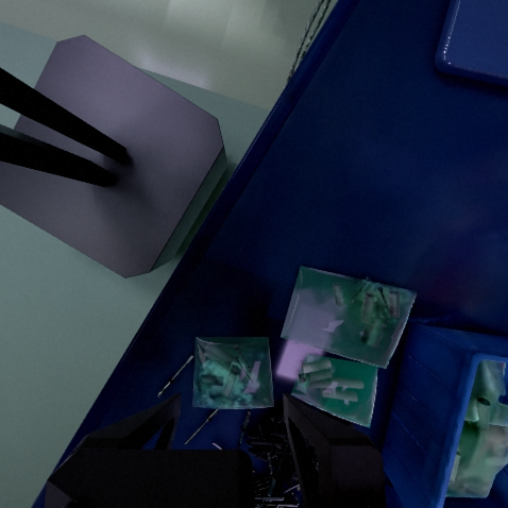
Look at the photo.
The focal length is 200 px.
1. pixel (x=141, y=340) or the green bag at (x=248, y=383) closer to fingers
the green bag at (x=248, y=383)
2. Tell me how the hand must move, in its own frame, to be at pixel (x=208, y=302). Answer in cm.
left 2.0 centimetres, then up 7.0 centimetres, then forward 1.2 centimetres
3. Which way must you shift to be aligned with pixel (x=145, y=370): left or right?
left
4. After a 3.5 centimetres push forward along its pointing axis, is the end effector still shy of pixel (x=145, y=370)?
nope
